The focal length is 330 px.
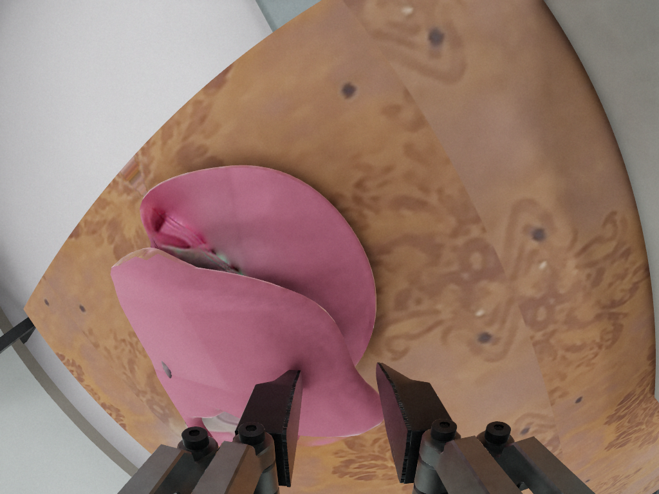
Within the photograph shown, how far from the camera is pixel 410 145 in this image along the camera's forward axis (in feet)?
0.52

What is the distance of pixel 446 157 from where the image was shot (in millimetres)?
159

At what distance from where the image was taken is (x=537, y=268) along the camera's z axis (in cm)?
17.2

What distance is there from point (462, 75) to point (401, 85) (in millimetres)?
33

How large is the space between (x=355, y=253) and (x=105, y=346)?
0.781ft

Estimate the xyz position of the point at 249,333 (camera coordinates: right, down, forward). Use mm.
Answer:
(-28, 31, 112)

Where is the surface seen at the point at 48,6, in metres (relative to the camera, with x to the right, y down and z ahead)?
(-1.177, -1.007, 0.755)

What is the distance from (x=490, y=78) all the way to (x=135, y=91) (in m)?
1.10

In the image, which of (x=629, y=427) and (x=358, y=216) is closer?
(x=358, y=216)

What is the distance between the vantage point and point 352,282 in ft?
0.57

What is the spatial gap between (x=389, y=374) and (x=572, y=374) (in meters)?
0.19

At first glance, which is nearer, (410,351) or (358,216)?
(358,216)

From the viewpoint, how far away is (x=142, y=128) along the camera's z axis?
2.982ft

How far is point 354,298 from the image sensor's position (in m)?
0.17

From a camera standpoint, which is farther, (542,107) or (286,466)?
(542,107)

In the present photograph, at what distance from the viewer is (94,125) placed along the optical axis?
91.8 centimetres

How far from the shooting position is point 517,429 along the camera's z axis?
0.22m
